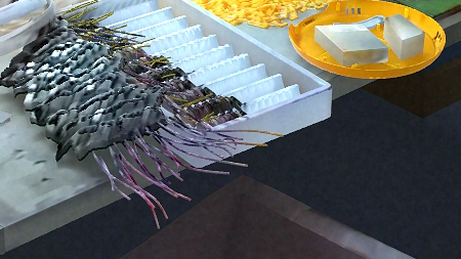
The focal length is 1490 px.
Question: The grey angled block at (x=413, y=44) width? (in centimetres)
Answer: 4

